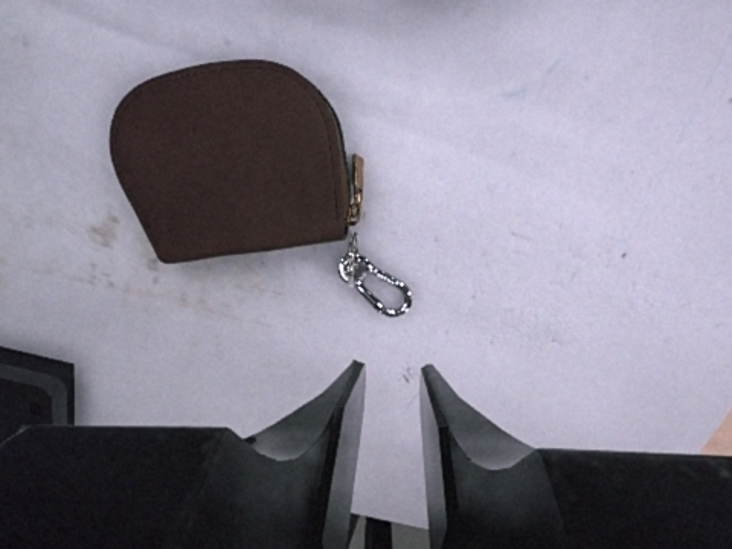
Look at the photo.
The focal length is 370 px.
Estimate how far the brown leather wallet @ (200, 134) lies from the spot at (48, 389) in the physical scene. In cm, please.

approx. 17.9 cm

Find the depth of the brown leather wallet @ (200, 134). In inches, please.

approx. 6.8 in

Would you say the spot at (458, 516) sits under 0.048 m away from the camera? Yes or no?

no

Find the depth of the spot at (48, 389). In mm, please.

approx. 227 mm

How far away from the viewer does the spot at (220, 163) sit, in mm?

approx. 177 mm

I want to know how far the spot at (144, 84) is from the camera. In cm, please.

approx. 17.1 cm

